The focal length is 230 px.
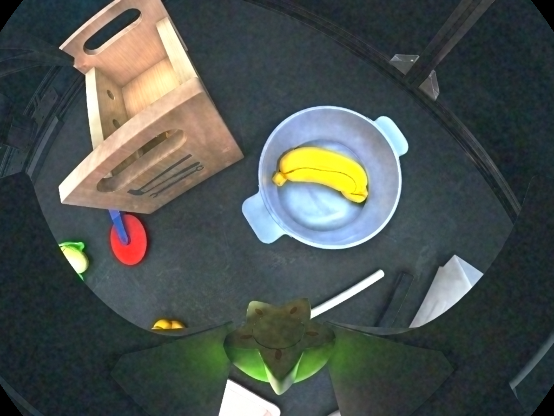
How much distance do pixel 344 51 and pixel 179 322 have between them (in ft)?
1.27

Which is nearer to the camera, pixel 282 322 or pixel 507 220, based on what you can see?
pixel 282 322

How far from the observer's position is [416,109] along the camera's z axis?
0.23 metres

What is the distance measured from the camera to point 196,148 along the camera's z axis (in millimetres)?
159

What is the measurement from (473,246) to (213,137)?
0.33 meters

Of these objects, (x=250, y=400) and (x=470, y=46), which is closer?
(x=470, y=46)

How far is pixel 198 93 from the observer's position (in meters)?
0.10

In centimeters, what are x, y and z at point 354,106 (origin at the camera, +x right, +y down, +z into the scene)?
(8.9, -11.6, 23.1)

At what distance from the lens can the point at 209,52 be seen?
0.799 ft

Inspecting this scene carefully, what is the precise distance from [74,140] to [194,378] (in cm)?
38.8

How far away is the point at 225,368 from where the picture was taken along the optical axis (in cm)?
8.0

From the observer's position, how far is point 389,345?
41 millimetres

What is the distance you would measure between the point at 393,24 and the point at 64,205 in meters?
0.51

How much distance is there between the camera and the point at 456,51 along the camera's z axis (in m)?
0.14

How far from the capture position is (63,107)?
0.784 feet

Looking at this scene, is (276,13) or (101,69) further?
(276,13)

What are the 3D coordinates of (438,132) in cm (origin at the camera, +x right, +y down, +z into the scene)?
(20.6, -9.6, 22.6)
